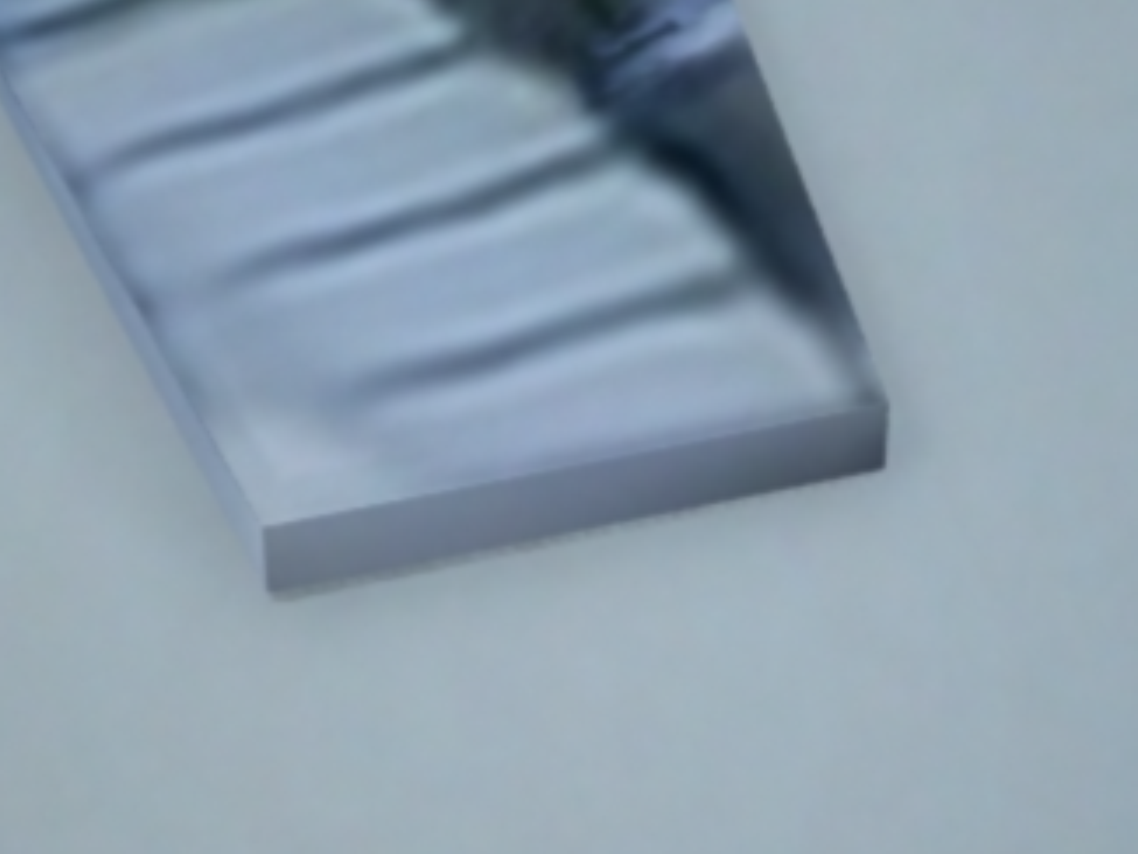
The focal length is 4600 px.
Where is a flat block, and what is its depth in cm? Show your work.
Pixel: (498, 43)
Edges: (98, 280), (745, 29)
Apparent span = sqrt((745 - 98)^2 + (280 - 29)^2) = 694 px
Real span: about 7.4 cm
Distance from the camera = focal length * real span / apparent span = 4600 * 7.4 / 694 = 49.0 cm
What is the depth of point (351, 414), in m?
0.439
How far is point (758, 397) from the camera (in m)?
0.441
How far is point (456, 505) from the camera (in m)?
0.433
